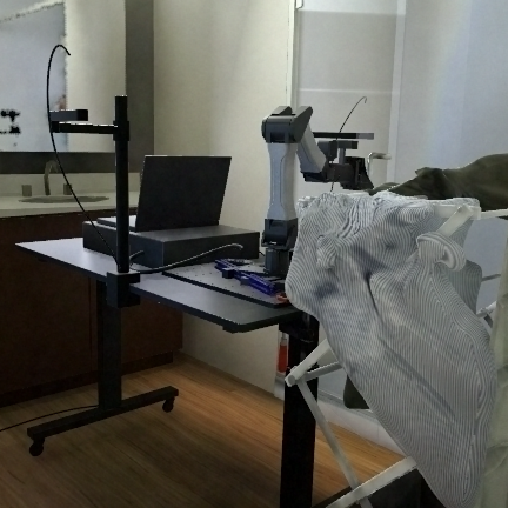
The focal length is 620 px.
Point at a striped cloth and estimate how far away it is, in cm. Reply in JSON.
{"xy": [403, 327], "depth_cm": 92.5}
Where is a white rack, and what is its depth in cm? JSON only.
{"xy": [361, 494], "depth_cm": 108.1}
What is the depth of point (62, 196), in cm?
290.5
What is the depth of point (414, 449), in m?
0.95
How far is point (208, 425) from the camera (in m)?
2.50
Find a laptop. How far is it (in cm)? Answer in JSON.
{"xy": [205, 182], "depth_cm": 199.8}
